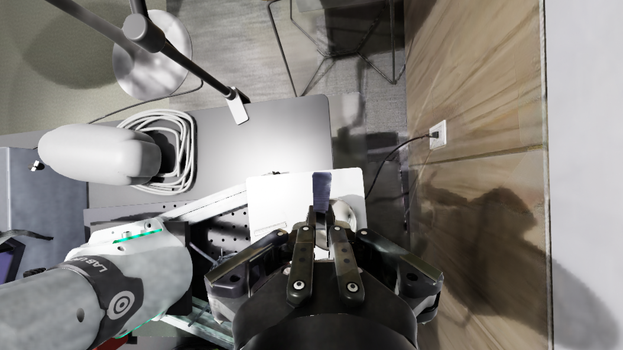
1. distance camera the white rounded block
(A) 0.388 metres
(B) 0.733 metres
(A)
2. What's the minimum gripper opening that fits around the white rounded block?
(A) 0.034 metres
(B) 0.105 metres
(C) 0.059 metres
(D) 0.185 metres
(B)
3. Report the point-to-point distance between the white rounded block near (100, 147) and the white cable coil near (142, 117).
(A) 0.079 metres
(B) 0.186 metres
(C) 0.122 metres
(C)
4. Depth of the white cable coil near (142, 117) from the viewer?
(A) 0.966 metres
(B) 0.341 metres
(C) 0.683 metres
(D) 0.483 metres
(D)
